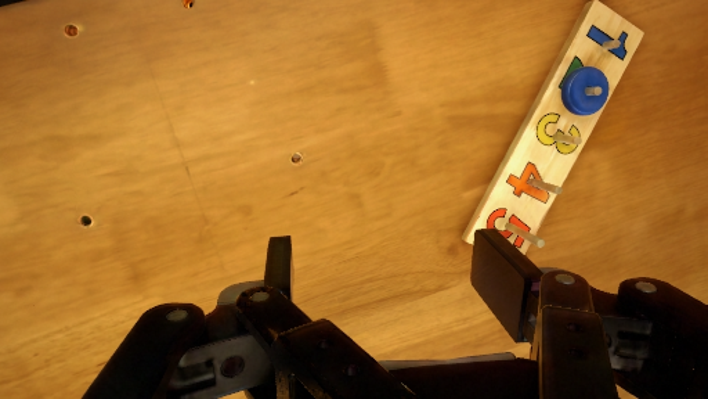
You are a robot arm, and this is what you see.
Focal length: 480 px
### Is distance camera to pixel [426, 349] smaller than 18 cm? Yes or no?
no

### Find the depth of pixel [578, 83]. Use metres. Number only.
0.38

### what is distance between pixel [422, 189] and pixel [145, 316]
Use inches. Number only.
12

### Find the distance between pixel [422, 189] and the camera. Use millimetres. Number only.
395

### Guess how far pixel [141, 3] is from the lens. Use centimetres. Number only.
33

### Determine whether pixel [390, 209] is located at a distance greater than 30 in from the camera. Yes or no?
no

